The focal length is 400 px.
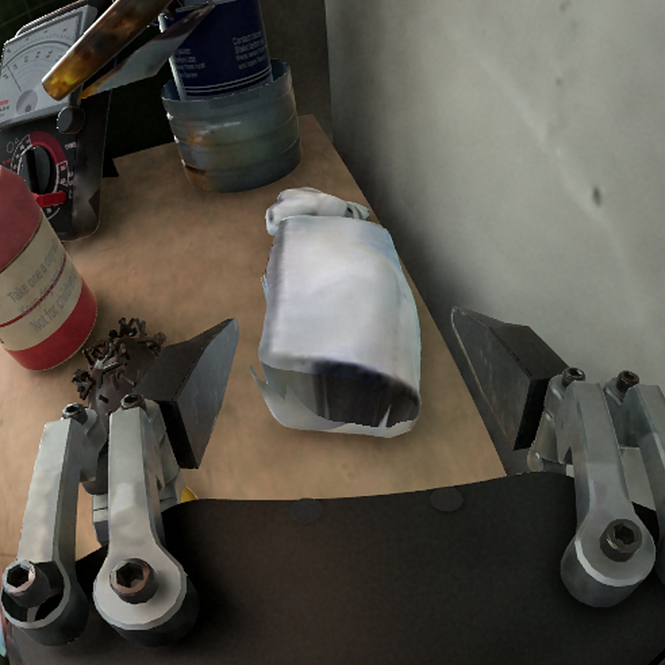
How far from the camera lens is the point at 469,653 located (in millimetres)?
30

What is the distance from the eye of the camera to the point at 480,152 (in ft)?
0.486

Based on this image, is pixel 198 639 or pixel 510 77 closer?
pixel 198 639

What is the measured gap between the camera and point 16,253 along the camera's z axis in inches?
5.02

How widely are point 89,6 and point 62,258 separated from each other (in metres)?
0.171

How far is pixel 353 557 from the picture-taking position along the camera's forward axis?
43mm

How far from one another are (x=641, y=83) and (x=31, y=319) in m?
0.241

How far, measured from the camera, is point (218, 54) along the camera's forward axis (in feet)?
0.620

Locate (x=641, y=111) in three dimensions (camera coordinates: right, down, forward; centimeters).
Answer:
(8.0, -5.3, 6.8)

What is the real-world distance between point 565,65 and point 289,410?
143 millimetres

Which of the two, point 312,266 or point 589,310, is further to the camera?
point 312,266

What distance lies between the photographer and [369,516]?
4.9 cm

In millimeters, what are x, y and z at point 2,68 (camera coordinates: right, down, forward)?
(-242, -190, 168)

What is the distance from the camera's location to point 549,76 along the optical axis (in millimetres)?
93

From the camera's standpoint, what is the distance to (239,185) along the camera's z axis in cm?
25.4

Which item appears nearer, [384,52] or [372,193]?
[384,52]

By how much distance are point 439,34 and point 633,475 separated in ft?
0.635
